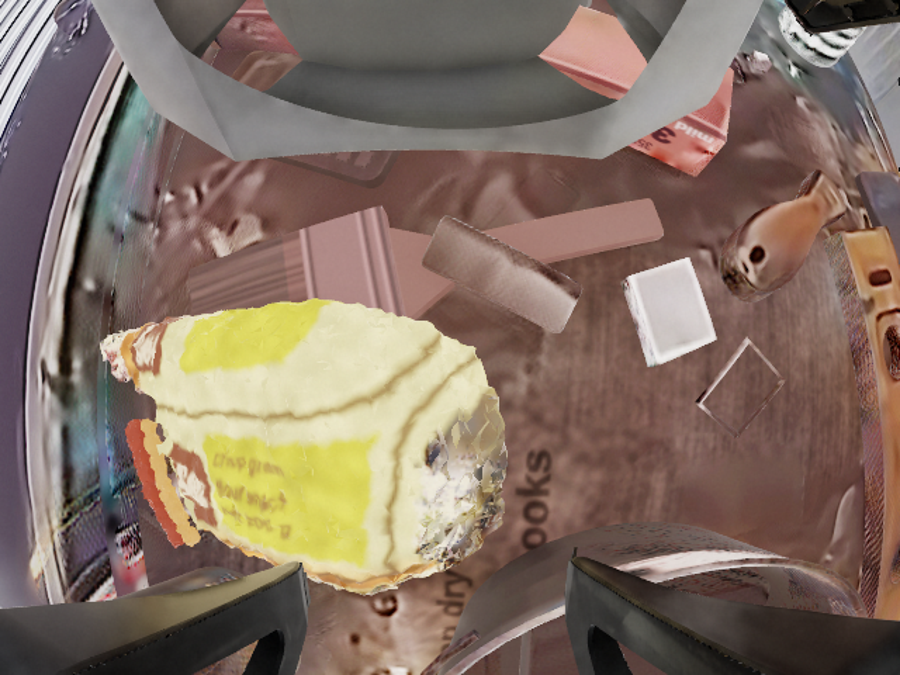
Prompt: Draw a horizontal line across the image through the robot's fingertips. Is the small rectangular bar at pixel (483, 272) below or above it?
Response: above

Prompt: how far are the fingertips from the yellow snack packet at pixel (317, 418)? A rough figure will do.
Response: roughly 3 in

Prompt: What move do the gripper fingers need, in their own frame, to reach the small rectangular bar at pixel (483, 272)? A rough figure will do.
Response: 1 in to the right, 3 in up and 4 in forward

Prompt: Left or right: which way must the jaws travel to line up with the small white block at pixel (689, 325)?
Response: right

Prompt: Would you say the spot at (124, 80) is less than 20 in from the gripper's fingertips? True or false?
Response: true

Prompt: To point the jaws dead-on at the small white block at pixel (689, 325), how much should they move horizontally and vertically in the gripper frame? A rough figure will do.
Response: 5 in to the right and 2 in up

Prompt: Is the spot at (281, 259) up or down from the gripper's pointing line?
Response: up

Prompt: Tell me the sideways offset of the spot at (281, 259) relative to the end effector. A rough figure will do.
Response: 3 in to the left

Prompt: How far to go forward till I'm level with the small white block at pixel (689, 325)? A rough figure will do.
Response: roughly 4 in

